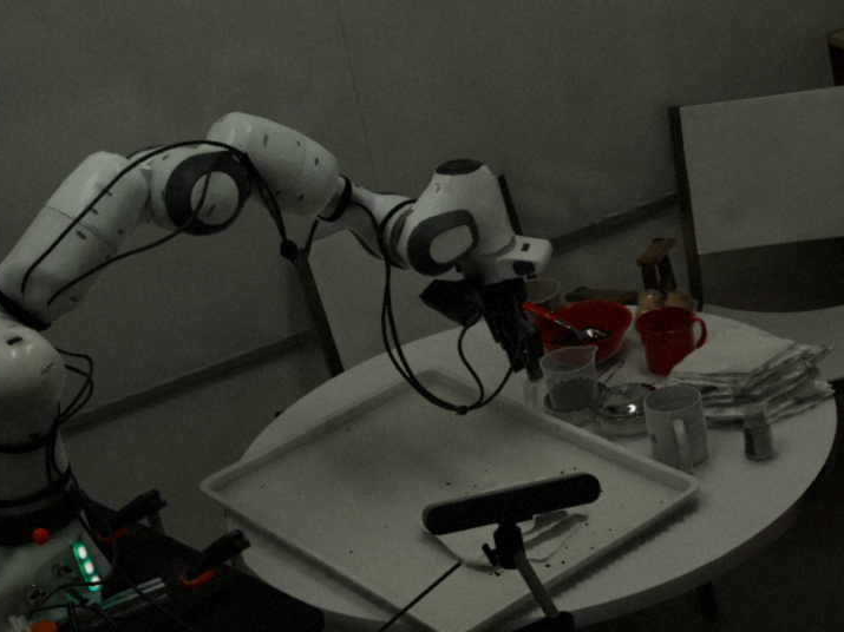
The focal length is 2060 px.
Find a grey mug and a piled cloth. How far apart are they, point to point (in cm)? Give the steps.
Grey mug: pixel (680, 443), depth ~ 281.6 cm
Piled cloth: pixel (789, 354), depth ~ 297.6 cm
Difference across the image ~ 20.7 cm
Depth difference = 297.6 - 281.6 = 16.0 cm
Distance = sqrt(difference across the image**2 + depth difference**2) = sqrt(20.7**2 + 16.0**2) = 26.2 cm
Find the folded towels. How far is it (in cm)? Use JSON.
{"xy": [726, 350], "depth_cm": 303.7}
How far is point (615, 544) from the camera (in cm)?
270.1
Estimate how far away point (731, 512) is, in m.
2.749
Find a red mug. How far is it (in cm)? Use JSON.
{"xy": [662, 328], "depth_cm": 319.6}
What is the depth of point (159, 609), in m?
2.565
